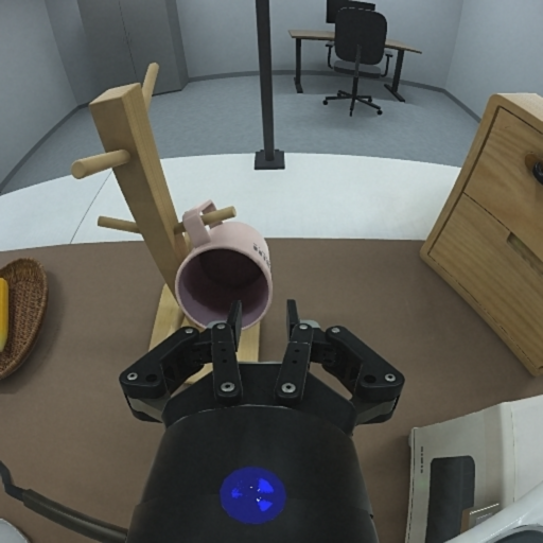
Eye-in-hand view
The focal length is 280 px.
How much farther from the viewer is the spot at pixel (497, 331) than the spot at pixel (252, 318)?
That's about 13.4 cm.
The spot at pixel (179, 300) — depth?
That's 22.4 cm.
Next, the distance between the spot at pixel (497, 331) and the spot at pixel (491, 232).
Looks like 18.6 cm.
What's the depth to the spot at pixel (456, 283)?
About 42.6 cm from the camera.
